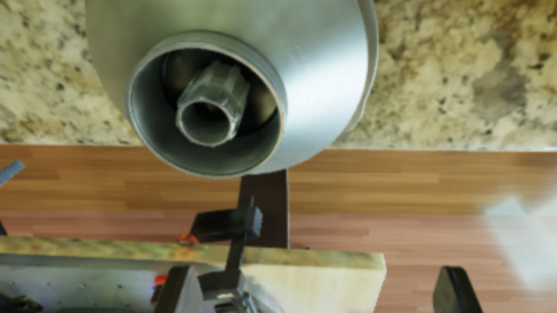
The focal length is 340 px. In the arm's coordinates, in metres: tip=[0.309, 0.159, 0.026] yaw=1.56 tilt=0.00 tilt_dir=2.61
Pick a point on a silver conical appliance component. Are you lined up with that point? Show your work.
Silver conical appliance component: pixel (229, 64)
Where the gripper would land: (313, 147)
Error right in the picture ≈ -0.034 m
Error up in the picture ≈ 0.047 m
Picture right, in the arm's axes = (cos(yaw), sin(yaw)) = (cos(1.56), sin(1.56)) = (0.011, 1.000)
Picture up, in the arm's axes = (-sin(yaw), cos(yaw)) = (-1.000, 0.011)
Move = error right · picture right + error up · picture up = -0.034 · (0.011, 1.000) + 0.047 · (-1.000, 0.011) = (-0.047, -0.033) m
New position = tip + move = (0.309, 0.159) + (-0.047, -0.033) = (0.262, 0.126) m
Length of the move = √((-0.047)² + (-0.033)²) = 0.057 m
Lined up (within 0.02 m)? 0.057 ≥ 0.02, so no
